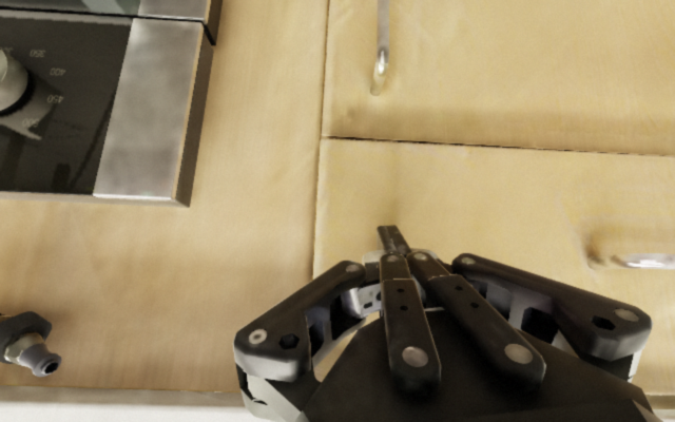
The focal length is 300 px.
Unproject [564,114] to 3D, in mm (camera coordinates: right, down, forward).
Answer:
(169, -72, 219)

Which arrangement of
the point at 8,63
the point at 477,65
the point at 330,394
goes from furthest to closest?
the point at 477,65 > the point at 8,63 > the point at 330,394

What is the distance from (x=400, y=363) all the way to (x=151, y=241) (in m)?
0.18

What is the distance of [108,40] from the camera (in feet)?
0.63

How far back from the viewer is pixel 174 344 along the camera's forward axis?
177 millimetres

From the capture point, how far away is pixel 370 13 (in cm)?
23.3

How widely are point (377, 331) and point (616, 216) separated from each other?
0.20 meters

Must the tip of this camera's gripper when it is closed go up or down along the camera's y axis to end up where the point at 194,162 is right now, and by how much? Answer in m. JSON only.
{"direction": "up", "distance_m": 0.049}

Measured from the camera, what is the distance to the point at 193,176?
19.7 centimetres

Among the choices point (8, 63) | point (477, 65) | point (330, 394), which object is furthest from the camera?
point (477, 65)

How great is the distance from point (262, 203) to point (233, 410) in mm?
118

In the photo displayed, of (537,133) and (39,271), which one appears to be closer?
(39,271)

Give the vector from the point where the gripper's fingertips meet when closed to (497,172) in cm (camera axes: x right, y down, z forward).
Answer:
(7.8, -4.3, 2.4)

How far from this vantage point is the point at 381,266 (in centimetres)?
12.2

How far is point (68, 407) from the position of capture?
0.15 metres

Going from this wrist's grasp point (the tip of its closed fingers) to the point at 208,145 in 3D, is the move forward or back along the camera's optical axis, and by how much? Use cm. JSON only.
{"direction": "forward", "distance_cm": 3.3}

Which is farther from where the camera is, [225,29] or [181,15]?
[225,29]

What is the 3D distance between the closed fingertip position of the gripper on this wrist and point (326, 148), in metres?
0.07

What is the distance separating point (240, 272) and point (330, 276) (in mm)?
94

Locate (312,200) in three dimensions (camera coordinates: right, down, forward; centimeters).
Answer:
(-1.7, -0.7, 20.0)

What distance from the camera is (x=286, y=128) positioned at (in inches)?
8.34

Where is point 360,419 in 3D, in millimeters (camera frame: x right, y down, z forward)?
(5, 46, 65)

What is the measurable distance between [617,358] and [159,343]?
21.1cm

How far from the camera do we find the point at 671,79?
0.23 meters

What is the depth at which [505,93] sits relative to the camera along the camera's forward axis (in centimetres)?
22.1

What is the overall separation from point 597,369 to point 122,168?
0.736ft

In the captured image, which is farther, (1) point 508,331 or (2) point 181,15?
(2) point 181,15
